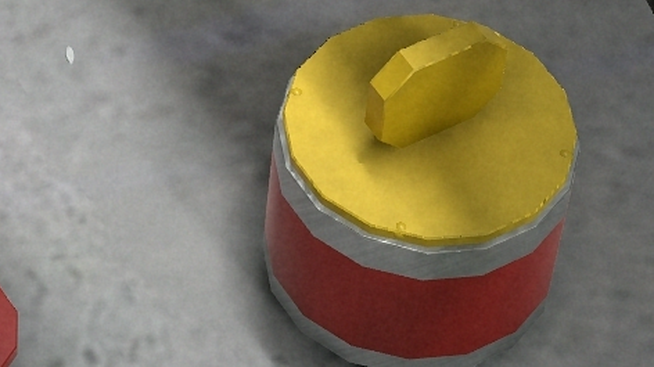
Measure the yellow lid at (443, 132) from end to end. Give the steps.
True size ≈ 4.8 cm
Edge pixels: (287, 95), (571, 162)
Apparent size = sqrt((571 - 287)^2 + (162 - 95)^2) = 292 px
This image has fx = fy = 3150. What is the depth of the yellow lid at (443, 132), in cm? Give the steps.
Distance = focal length * true size / apparent size = 3150 * 4.8 / 292 = 51.8 cm
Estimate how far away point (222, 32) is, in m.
0.582
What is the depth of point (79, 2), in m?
0.585
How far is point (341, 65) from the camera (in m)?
0.529
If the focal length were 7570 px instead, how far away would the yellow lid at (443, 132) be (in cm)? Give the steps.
Distance = focal length * true size / apparent size = 7570 * 4.8 / 292 = 124.4 cm
